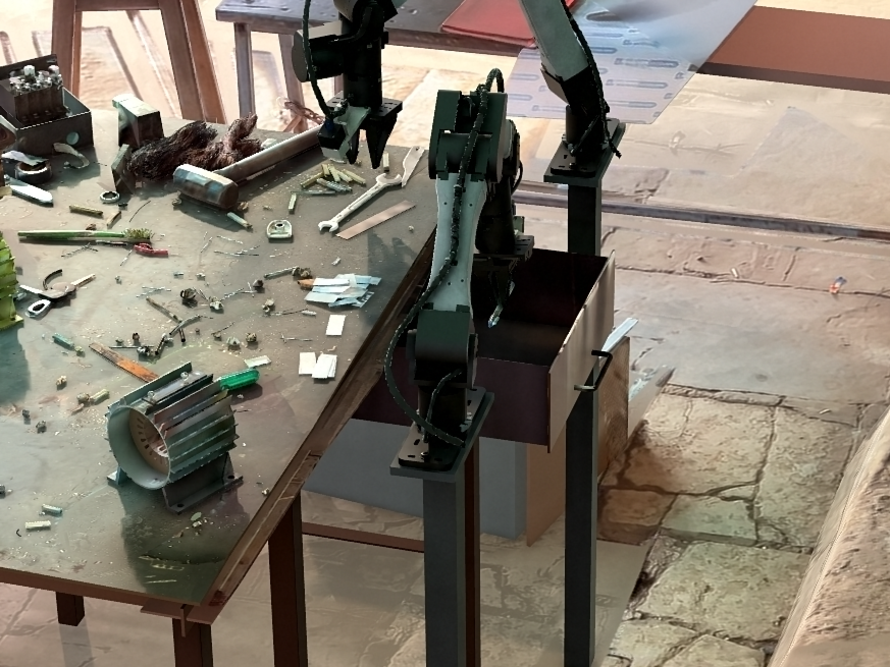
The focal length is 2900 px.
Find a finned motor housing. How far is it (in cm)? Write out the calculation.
Position in the image: (191, 442)
Endpoints: (108, 480), (232, 409)
Apparent span = √((232 − 108)² + (480 − 409)²) = 143 px
Actual span ≈ 18.6 cm
Distance from the camera = focal length × actual span / apparent span = 2900 × 18.6 / 143 = 377.2 cm
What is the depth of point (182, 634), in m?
3.428
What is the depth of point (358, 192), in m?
4.346
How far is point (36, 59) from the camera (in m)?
4.519
